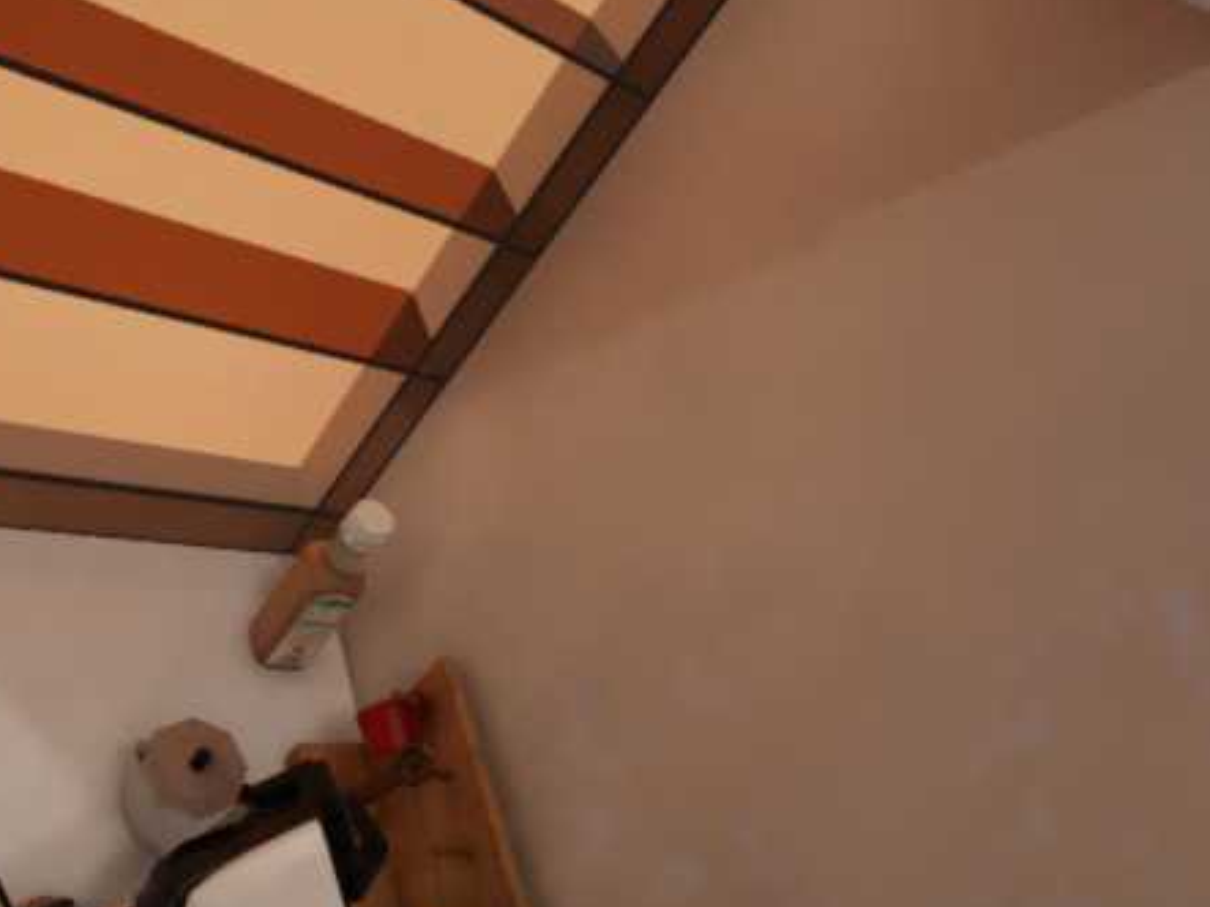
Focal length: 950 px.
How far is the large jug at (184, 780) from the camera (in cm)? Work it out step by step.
True size: about 9.6 cm
Edge pixels: (120, 808), (242, 756)
Size in the image = sqrt((242 - 120)^2 + (808 - 756)^2) = 133 px
Depth = focal length * true size / size in the image = 950 * 9.6 / 133 = 68.6 cm
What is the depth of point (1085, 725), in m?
0.411
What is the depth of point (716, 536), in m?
0.587
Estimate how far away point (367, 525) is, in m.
0.774
